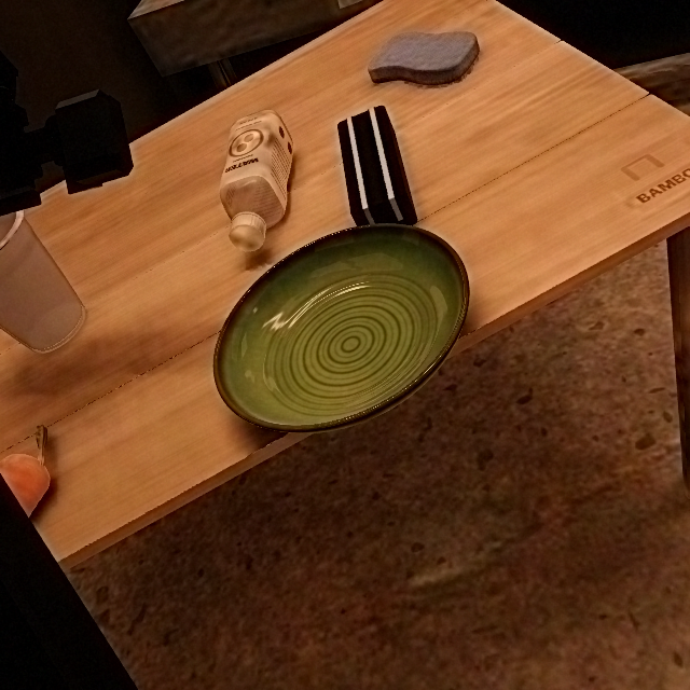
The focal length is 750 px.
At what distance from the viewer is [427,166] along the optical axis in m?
0.698

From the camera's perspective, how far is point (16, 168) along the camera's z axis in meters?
0.537

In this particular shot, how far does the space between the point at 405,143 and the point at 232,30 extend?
2.395 ft

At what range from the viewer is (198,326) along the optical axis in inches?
26.47

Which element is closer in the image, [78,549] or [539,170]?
[78,549]

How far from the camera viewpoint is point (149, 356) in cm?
67.1

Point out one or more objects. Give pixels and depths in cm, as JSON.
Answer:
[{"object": "navy blue striped block", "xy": [387, 190], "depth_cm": 63.8}, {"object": "green round dish", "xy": [297, 330], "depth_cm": 60.4}, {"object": "white plastic bottle", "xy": [248, 188], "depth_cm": 69.0}, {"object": "blue sponge", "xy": [435, 50], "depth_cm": 79.8}]

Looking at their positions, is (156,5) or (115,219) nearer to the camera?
(115,219)

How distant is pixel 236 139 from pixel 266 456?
1.161 feet

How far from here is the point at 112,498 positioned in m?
0.573

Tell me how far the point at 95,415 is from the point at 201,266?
0.588 feet

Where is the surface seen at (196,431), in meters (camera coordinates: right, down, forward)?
(-0.116, 0.068, 0.585)

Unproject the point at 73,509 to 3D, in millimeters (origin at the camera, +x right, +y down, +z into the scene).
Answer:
(-210, 128, 581)

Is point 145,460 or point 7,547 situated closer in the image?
point 7,547

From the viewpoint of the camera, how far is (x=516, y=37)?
788 millimetres

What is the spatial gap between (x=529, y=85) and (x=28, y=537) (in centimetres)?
64.0

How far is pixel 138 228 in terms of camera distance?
0.831 metres

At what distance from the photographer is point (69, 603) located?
0.230m
